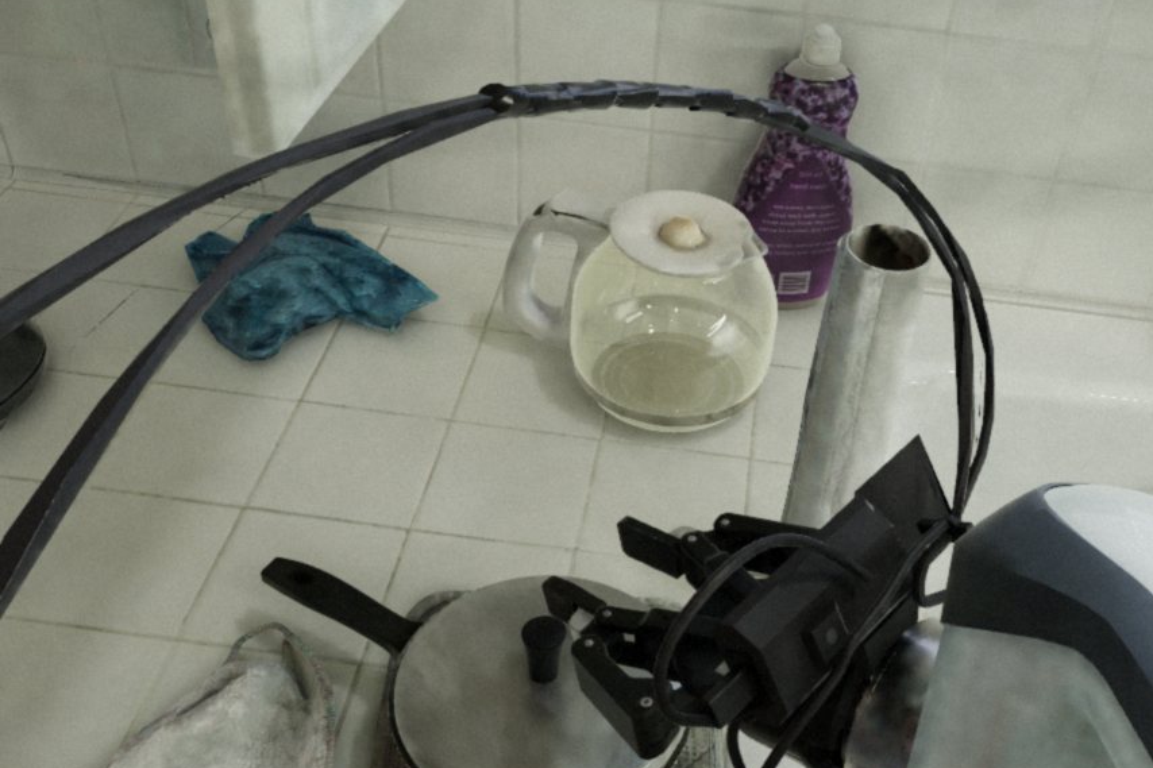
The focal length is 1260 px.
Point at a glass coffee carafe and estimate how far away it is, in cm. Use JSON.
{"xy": [704, 274], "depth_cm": 84.8}
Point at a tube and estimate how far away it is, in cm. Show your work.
Position in the image: (891, 273)
Opposite edges: (811, 367), (901, 387)
Apparent size = √((901 - 811)² + (387 - 367)²) = 92 px
Real size ≈ 4.9 cm
Depth = focal length · real size / apparent size = 1260 · 4.9 / 92 = 67.1 cm
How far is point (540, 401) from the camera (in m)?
0.947
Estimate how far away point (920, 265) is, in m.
0.646
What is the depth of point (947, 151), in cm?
101.8
